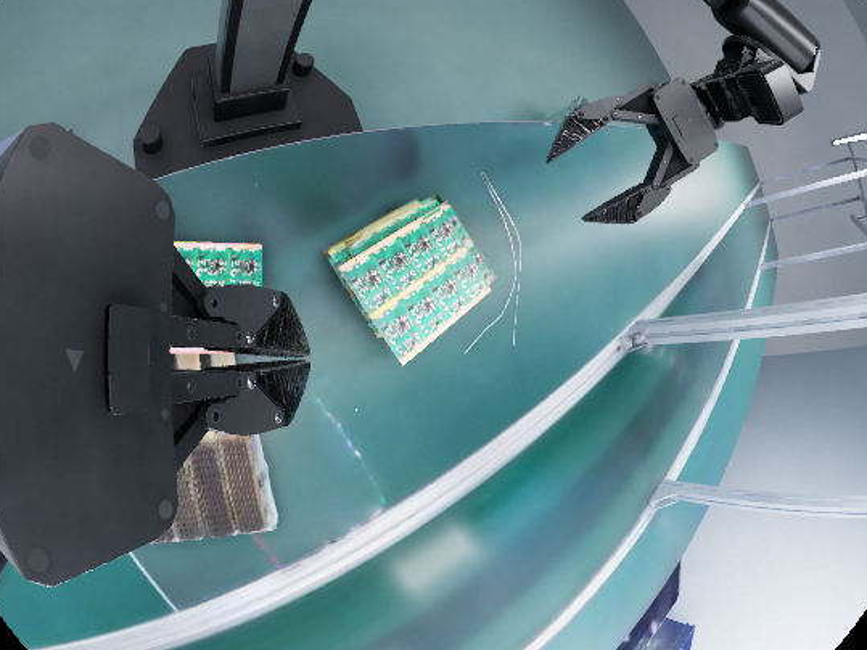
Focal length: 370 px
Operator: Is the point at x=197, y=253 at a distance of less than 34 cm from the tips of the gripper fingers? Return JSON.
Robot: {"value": true}
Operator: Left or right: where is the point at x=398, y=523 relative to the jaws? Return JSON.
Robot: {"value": "right"}
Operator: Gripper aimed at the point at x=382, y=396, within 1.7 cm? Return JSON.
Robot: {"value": false}
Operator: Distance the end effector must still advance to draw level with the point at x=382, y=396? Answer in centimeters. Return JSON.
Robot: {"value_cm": 16.6}
